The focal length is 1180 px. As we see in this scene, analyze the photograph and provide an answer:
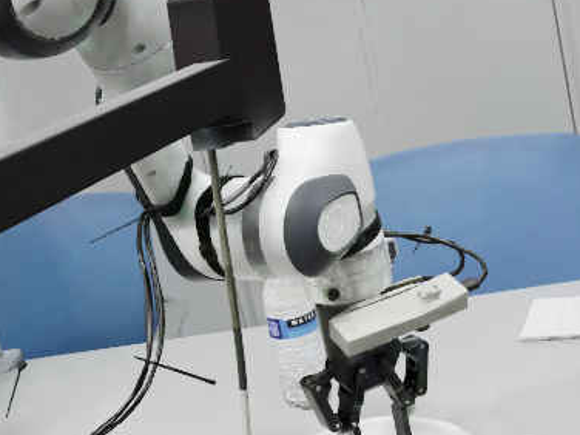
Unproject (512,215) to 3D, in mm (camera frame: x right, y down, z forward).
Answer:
(367, -4, 1961)

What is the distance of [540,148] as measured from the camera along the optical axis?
193.6 centimetres

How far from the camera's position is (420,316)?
1.103m

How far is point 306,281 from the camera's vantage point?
45.70 inches

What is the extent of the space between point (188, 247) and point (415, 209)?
3.264 feet

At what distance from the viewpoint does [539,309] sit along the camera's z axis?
1621mm

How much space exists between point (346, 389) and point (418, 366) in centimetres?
7.8

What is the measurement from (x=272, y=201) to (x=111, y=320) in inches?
50.77

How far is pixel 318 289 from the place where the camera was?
1.148m

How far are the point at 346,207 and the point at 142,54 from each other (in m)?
0.279

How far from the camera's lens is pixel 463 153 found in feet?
6.561

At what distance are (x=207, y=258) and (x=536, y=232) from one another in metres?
0.982

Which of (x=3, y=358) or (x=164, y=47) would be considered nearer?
(x=164, y=47)

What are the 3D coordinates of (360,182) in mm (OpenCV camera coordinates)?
(66, -33, 1119)

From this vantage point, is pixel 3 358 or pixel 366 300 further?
pixel 3 358

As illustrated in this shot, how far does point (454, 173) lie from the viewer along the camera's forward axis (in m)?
2.007

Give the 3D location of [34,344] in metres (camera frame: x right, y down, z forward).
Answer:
(-0.505, 0.252, 2.312)

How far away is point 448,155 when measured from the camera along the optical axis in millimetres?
2011

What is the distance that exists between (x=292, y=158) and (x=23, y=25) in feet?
1.298

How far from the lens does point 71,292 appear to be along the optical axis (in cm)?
230.0

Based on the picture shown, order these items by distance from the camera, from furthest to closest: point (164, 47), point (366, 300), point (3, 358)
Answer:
point (3, 358) → point (366, 300) → point (164, 47)

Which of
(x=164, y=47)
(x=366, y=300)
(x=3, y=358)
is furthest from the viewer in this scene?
(x=3, y=358)
